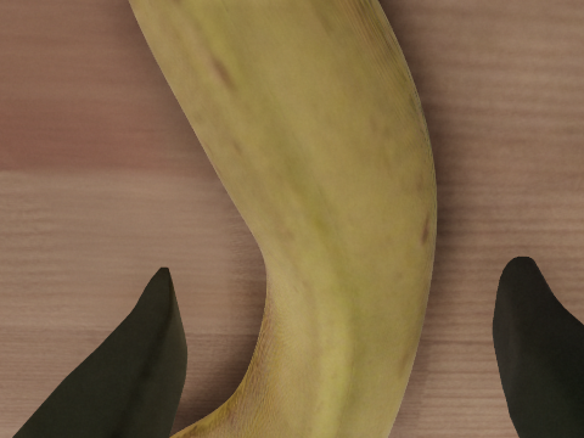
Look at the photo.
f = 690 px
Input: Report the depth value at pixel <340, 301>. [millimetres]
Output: 118 millimetres
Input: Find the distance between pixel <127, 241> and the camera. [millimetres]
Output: 157 millimetres
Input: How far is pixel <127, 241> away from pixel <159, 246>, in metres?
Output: 0.007 metres
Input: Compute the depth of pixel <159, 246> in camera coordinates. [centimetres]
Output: 15.8 centimetres
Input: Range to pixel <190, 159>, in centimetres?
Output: 14.5 centimetres
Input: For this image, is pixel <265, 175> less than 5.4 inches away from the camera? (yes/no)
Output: yes
